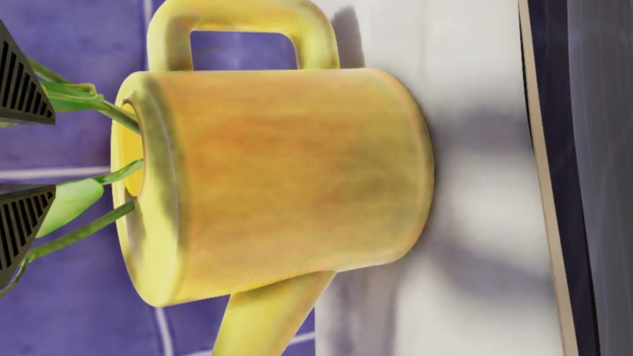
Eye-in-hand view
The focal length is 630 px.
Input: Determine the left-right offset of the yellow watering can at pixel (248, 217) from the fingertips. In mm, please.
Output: 74 millimeters to the right
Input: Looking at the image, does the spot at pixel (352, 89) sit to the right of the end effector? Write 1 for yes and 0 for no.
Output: 1
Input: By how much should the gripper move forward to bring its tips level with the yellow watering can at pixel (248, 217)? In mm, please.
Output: approximately 32 millimeters
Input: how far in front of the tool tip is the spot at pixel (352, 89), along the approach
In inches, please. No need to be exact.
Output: approximately 3 inches
